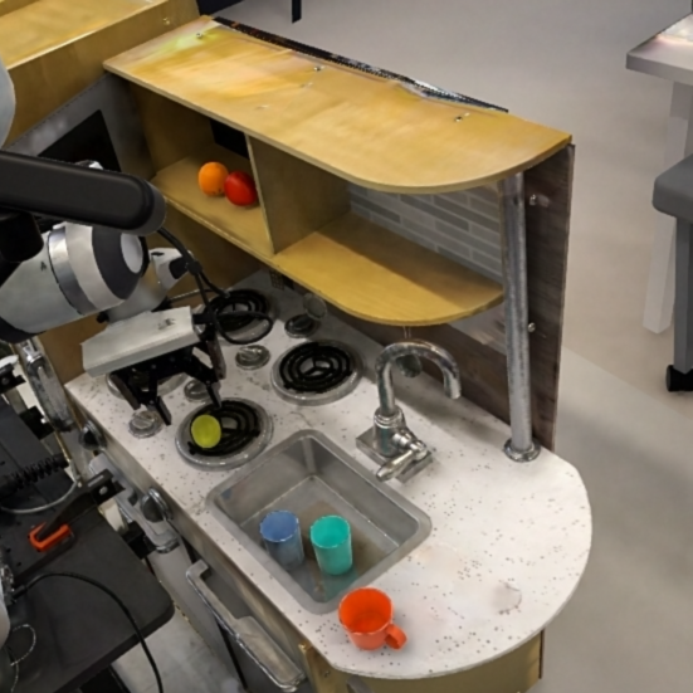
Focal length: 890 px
Prompt: Measure the width of the teal cup at x=331, y=540 from the image.
A: 6.8 cm
B: 4.5 cm
Response: B

Prompt: Please estimate how far the teal cup at x=331, y=540 lies from the orange cup at x=369, y=613.
A: 8.1 cm
B: 31.3 cm
C: 61.5 cm
D: 15.9 cm
Response: D

Prompt: the orange cup at x=369, y=613 vs the orange fruit, which is further away
A: the orange cup
B: the orange fruit
Response: B

Prompt: What's nearer the camera in this picture, the yellow lemon or the faucet?
A: the yellow lemon
B: the faucet
Response: B

